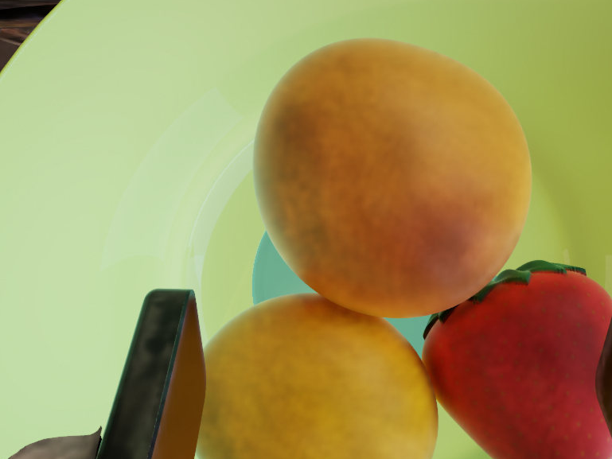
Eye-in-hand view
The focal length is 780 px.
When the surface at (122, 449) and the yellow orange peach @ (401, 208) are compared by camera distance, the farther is the yellow orange peach @ (401, 208).
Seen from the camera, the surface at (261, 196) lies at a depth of 157 millimetres.
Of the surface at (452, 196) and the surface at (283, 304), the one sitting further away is the surface at (283, 304).
